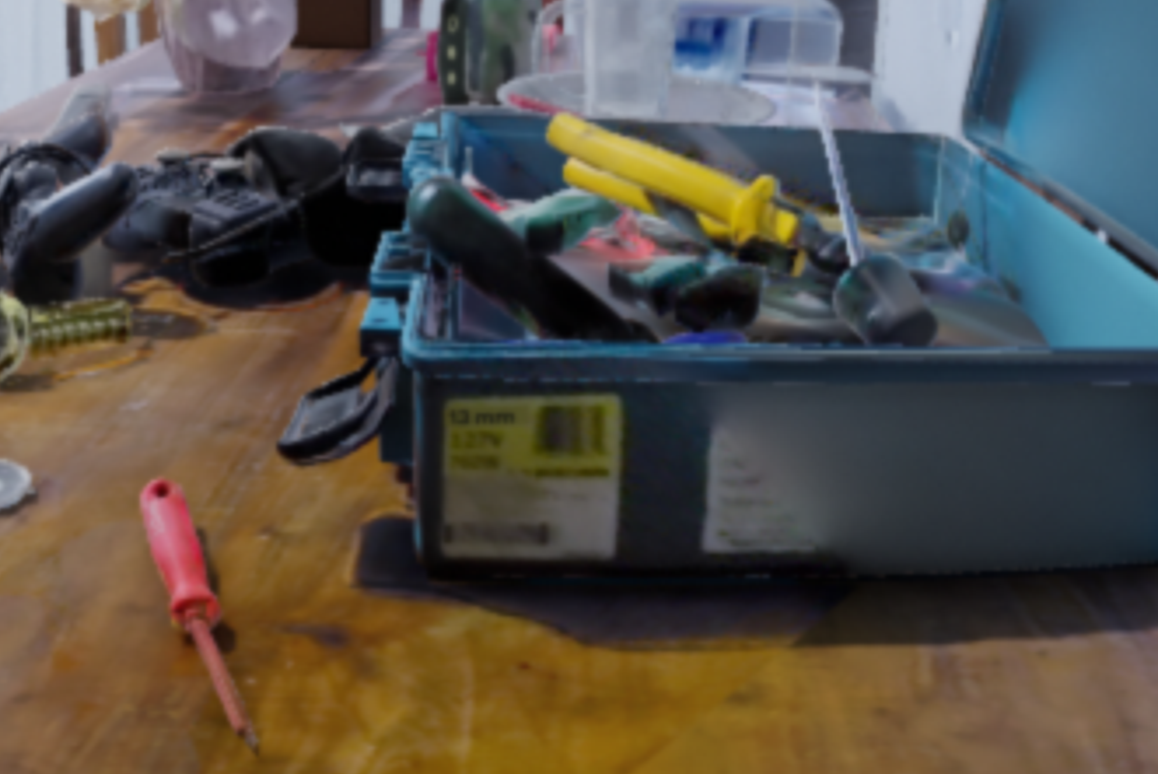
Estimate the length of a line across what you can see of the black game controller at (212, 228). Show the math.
Physical size ≈ 7.0 cm
Endpoints: (195, 276), (237, 161)
Size in the image = √((237 - 195)² + (276 - 161)²) = 122 px
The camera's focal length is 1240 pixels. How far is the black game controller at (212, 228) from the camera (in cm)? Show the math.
Distance = focal length · physical size / size in the image = 1240 · 7.0 / 122 = 71.1 cm
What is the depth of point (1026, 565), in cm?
40.3
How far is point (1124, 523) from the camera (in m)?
0.398
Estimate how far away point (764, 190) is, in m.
0.532
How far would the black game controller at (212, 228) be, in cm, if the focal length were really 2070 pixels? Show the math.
Distance = focal length · physical size / size in the image = 2070 · 7.0 / 122 = 118.8 cm
